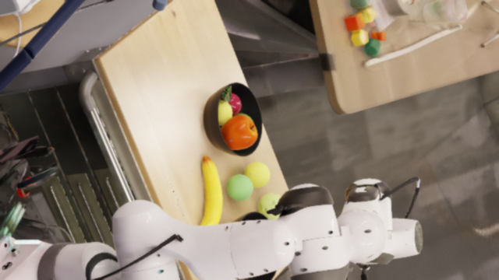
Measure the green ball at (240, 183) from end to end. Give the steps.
Actual span: about 6.0 cm
Edge pixels: (240, 174), (240, 200)
Span in the image = 200 - 174 = 26 px
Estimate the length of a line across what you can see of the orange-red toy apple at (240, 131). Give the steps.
Actual span: about 7.7 cm
Edge pixels: (224, 140), (254, 125)
Span in the image = sqrt((254 - 224)^2 + (140 - 125)^2) = 34 px
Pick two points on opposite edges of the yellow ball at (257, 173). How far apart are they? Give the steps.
Actual span: about 6.0 cm
Edge pixels: (250, 163), (266, 184)
Span in the image = sqrt((266 - 250)^2 + (184 - 163)^2) = 26 px
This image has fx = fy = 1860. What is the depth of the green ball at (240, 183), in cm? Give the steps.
Depth = focal length * actual span / span in the image = 1860 * 6.0 / 26 = 429.2 cm
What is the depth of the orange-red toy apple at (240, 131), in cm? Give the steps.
Depth = focal length * actual span / span in the image = 1860 * 7.7 / 34 = 421.2 cm
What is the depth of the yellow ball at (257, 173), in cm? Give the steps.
Depth = focal length * actual span / span in the image = 1860 * 6.0 / 26 = 429.2 cm
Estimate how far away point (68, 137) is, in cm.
407.9
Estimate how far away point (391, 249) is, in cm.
395.6
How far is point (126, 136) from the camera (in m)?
4.012
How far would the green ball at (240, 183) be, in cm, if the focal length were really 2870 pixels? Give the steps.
Depth = focal length * actual span / span in the image = 2870 * 6.0 / 26 = 662.3 cm
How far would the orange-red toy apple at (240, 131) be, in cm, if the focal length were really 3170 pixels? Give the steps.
Depth = focal length * actual span / span in the image = 3170 * 7.7 / 34 = 717.9 cm
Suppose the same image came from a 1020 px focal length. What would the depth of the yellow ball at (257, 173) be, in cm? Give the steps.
Depth = focal length * actual span / span in the image = 1020 * 6.0 / 26 = 235.4 cm
